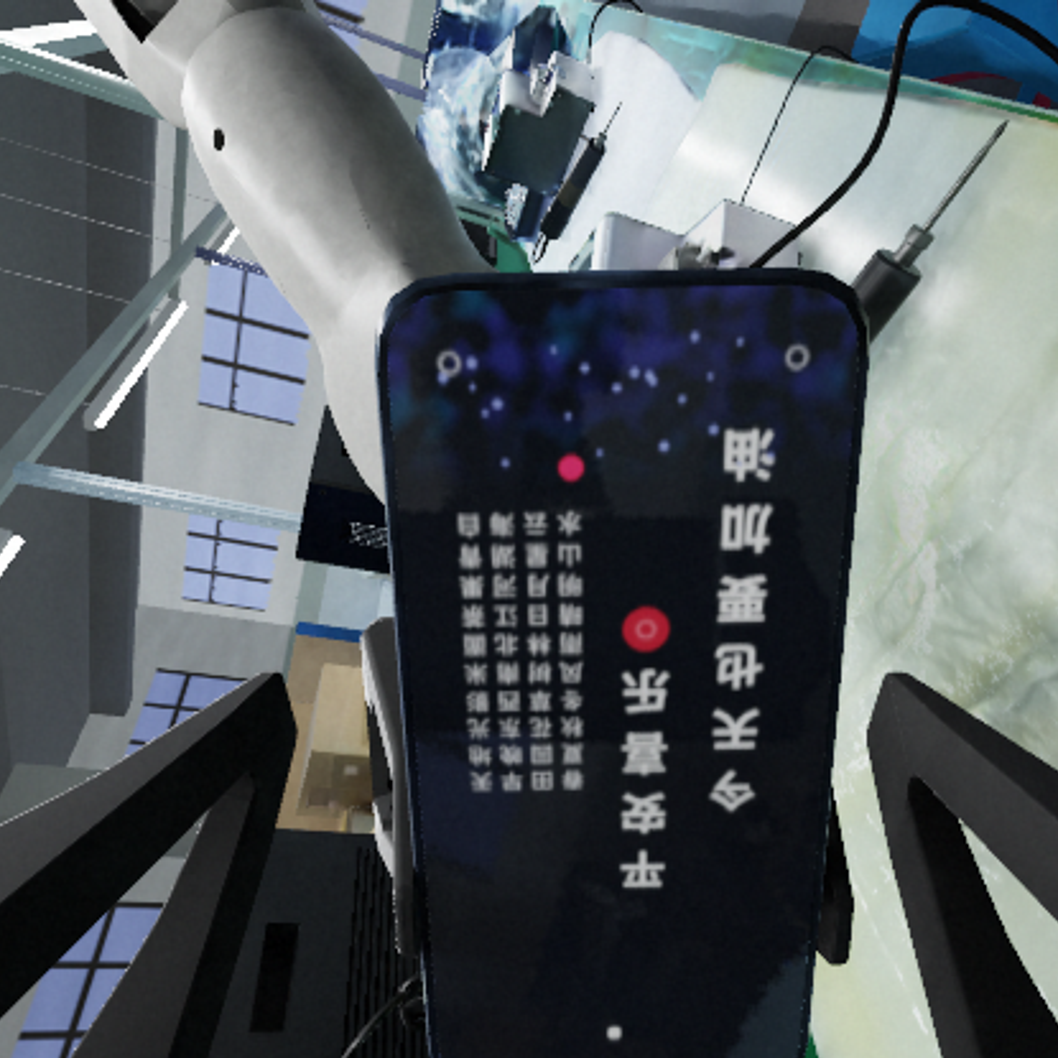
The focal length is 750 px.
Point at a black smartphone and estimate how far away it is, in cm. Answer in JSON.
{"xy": [664, 949], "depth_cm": 14.1}
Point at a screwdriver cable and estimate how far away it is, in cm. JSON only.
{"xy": [1036, 42], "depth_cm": 45.9}
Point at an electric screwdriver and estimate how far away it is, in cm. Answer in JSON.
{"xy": [567, 192], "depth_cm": 118.9}
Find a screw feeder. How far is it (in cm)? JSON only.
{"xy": [554, 123], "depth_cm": 124.7}
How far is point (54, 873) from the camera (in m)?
0.068
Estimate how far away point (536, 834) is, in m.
0.134
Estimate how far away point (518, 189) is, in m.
1.472
